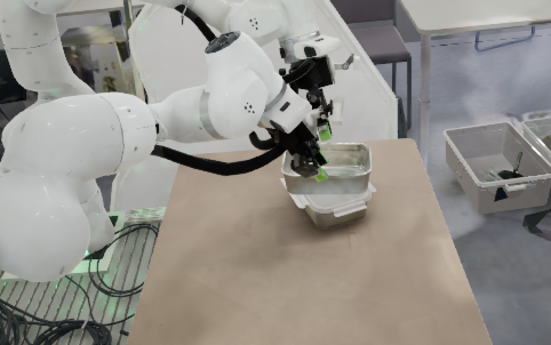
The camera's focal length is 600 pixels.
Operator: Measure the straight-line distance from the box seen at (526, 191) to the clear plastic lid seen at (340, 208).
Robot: 1.73 metres.
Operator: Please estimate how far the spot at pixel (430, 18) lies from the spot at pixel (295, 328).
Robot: 1.68 metres.
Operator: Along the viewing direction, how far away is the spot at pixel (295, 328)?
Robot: 1.03 metres.
